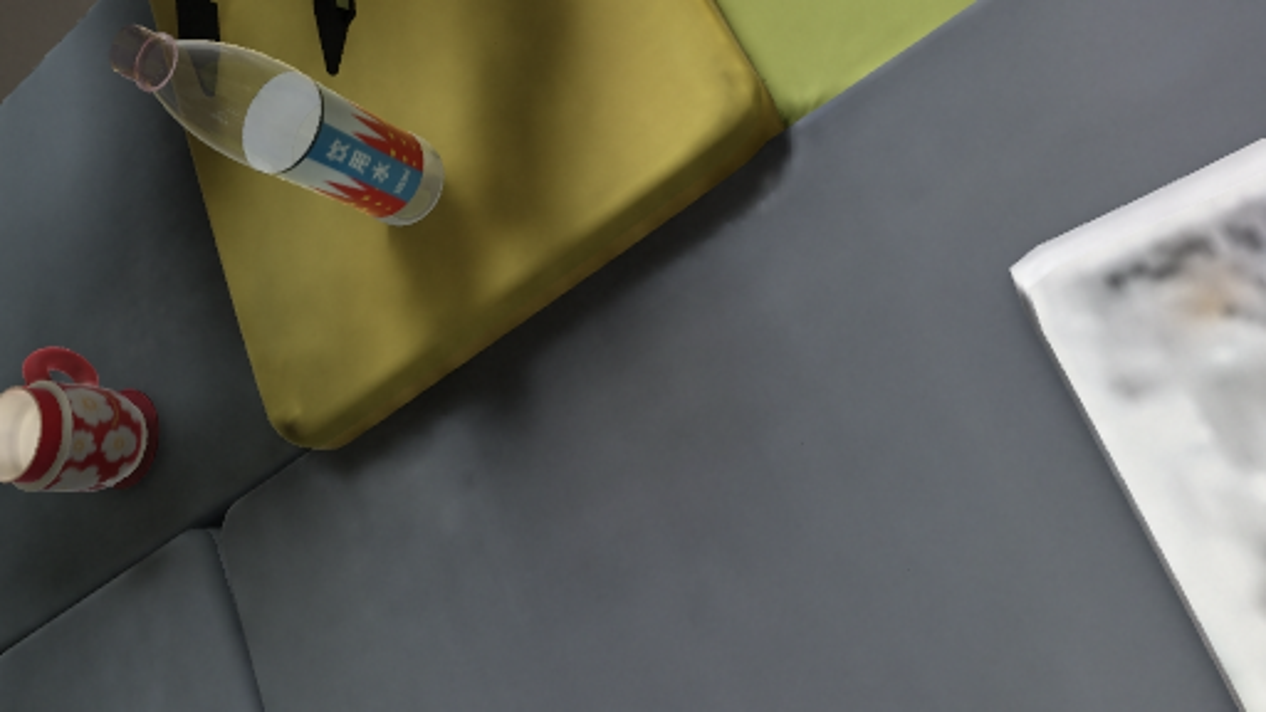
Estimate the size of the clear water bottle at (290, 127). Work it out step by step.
Physical span ≈ 21.4 cm
Endpoints: (113, 39), (437, 200)
Span in the image = √((437 - 113)² + (200 - 39)²) = 362 px
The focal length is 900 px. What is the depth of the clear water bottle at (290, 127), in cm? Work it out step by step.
Depth = focal length · physical span / span in the image = 900 · 21.4 / 362 = 53.2 cm
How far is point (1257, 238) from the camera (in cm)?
44.2
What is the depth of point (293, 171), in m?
0.543
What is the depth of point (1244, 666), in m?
0.418
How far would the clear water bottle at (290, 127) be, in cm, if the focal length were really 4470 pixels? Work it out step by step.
Depth = focal length · physical span / span in the image = 4470 · 21.4 / 362 = 264.2 cm
